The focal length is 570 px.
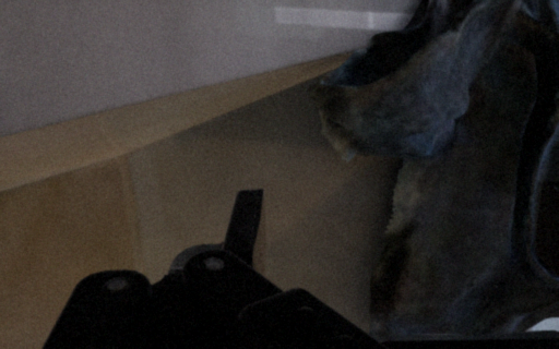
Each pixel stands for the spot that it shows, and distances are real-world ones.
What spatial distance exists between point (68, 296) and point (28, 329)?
0.96 inches

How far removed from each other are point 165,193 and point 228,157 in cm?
4.3

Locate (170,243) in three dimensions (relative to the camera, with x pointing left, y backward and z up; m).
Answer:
(0.061, -0.320, -0.039)

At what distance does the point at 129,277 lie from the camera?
4.31 inches

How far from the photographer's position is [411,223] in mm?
266

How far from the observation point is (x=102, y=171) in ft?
0.973

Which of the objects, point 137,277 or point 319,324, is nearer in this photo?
point 319,324

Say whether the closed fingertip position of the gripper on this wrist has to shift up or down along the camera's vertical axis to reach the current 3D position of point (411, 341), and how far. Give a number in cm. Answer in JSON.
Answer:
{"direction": "down", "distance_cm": 1.9}

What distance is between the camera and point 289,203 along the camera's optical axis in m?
0.299

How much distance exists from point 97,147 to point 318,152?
0.108 m

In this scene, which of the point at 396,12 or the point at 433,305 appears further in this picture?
the point at 433,305

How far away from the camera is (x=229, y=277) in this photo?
10.8 centimetres

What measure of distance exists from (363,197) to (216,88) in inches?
4.90

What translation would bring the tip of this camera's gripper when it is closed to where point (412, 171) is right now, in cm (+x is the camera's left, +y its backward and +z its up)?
(-2.9, -10.2, 0.9)

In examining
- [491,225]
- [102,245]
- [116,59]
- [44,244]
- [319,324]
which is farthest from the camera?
[102,245]

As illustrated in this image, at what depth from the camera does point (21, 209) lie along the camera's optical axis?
10.68 inches

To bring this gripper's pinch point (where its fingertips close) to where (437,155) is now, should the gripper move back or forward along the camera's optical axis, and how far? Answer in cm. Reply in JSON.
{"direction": "forward", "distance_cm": 9.3}

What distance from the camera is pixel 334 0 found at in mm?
213

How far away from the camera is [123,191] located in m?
0.309

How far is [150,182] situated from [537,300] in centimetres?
21.0

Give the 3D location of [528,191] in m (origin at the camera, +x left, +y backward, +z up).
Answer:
(-0.118, -0.271, -0.008)

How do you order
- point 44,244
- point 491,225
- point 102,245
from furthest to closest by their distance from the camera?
point 102,245 → point 44,244 → point 491,225

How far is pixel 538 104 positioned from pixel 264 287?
218 mm

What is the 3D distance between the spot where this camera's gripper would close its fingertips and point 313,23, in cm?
7.8

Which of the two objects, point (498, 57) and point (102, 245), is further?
point (102, 245)

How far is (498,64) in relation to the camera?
26.3 centimetres

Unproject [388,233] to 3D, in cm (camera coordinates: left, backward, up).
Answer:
(-5.2, -27.1, -2.8)
